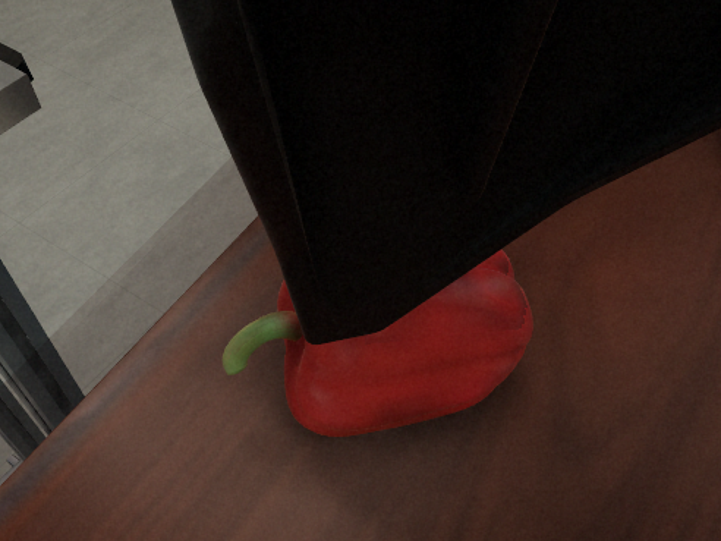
Nearer to camera: the point at (293, 254), or the point at (126, 510)? Answer: The point at (293, 254) is closest.
Calculate the distance from the point at (324, 119) to the point at (37, 494). Answer: I'd say 0.15m.
What's the depth to the point at (276, 357)? Answer: About 0.20m from the camera.
